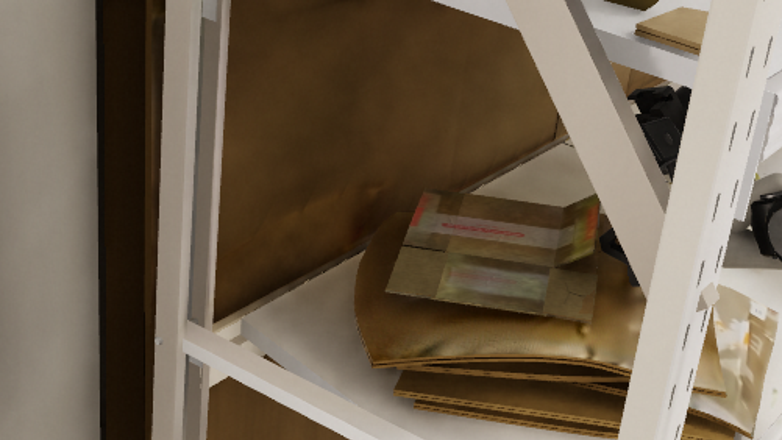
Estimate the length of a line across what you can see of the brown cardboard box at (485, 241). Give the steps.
Actual size ≈ 19.0 cm
Opposite edges: (407, 230), (597, 259)
Apparent size = √((597 − 407)² + (259 − 230)²) = 192 px
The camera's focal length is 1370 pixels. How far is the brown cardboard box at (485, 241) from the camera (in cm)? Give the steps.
Depth = focal length × actual size / apparent size = 1370 × 19.0 / 192 = 135.6 cm
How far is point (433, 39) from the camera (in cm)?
151.7
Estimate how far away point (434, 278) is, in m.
1.284
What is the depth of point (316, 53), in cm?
134.4
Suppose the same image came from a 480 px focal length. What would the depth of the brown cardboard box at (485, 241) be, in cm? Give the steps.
Depth = focal length × actual size / apparent size = 480 × 19.0 / 192 = 47.5 cm
